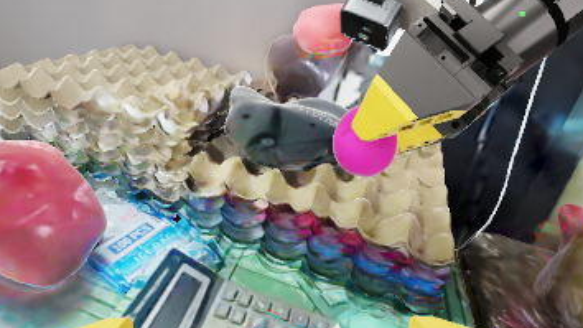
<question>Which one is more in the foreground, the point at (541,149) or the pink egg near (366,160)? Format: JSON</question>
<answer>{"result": "pink egg near (366,160)"}</answer>
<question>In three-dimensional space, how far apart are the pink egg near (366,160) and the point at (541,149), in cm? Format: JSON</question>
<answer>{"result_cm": 66.1}</answer>
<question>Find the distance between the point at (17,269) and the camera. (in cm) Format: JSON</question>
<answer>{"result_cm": 31.2}</answer>
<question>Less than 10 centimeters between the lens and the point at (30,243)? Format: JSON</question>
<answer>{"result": false}</answer>
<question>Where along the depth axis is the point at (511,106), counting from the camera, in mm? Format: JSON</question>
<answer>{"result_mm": 743}</answer>
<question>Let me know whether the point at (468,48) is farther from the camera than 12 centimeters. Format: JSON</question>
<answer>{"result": true}</answer>
